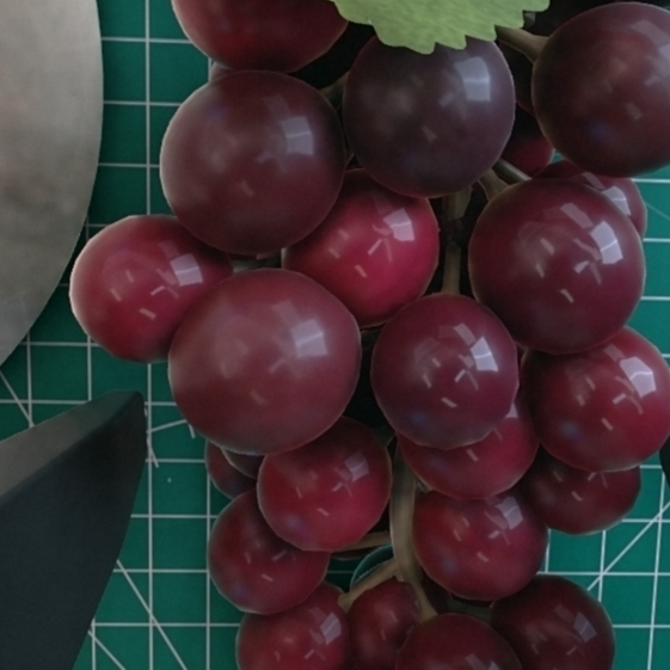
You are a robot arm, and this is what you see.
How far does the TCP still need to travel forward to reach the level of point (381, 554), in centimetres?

Point (381, 554): 0.6 cm.

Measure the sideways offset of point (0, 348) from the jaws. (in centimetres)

From here, 6.4 cm left.

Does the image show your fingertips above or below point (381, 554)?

In the image, the fingertips are above point (381, 554).

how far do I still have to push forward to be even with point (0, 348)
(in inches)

0.7 in in the pointing direction.

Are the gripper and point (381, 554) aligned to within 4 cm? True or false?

True

